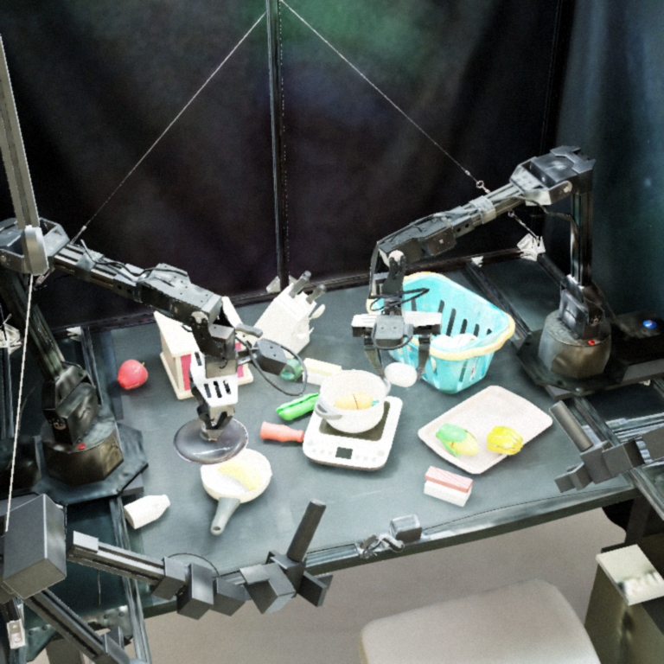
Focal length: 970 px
How distant is the spot at (325, 381) from the pot at pixel (340, 417)?
Approximately 0.09 metres.
Depth comparison between the white egg at pixel (408, 377) and the spot at (526, 224): which is farther?
The spot at (526, 224).
Which one's nearer, the pot at pixel (340, 417) or the spot at (299, 248)?
The pot at pixel (340, 417).
Quick one: depth of the spot at (591, 456)?
Approximately 1.42 metres.
Camera distance of the spot at (478, 245)?
Approximately 2.23 metres.
How distant is the spot at (75, 41) from the white egg at pixel (408, 377)?
Approximately 0.83 metres.
Depth-wise, the spot at (75, 41) or the spot at (563, 72): which comes first?
The spot at (75, 41).
